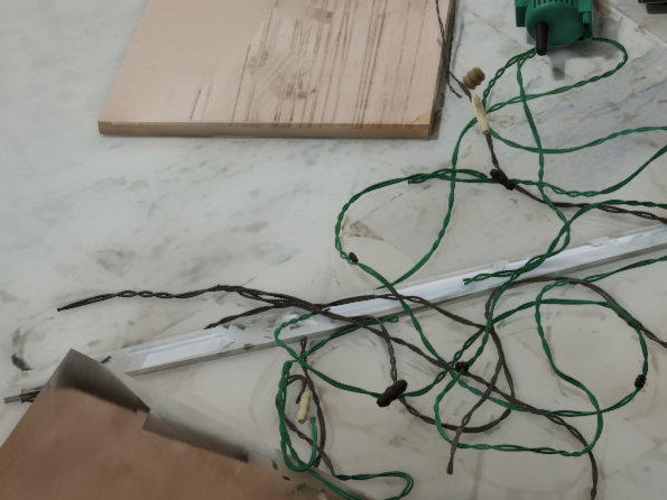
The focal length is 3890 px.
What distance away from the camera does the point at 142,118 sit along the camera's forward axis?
412.1 cm

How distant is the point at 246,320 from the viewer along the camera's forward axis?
3.874m

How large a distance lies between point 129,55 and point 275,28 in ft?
0.528

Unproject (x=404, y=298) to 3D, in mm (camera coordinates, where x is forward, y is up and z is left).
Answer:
(3861, -48, -70)

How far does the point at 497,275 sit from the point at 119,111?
1.641 feet

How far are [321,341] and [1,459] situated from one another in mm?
373

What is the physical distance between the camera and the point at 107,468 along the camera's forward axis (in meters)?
3.643

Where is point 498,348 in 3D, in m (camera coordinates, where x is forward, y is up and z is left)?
(3.805, -0.096, -0.161)

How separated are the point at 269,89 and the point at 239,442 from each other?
0.566m

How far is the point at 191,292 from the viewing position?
3.914m

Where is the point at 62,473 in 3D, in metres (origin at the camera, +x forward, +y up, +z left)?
(3.632, -0.209, 0.253)

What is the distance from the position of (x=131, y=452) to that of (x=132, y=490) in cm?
5.1

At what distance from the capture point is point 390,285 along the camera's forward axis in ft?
12.725

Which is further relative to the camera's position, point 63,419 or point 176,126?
point 176,126

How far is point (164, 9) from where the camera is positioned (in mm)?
4265

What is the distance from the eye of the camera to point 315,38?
4203 mm

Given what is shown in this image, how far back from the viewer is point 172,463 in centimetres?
366.3

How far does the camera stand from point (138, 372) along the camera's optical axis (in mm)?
3833

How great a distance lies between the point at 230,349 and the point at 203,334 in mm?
36

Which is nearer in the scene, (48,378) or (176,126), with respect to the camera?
(48,378)
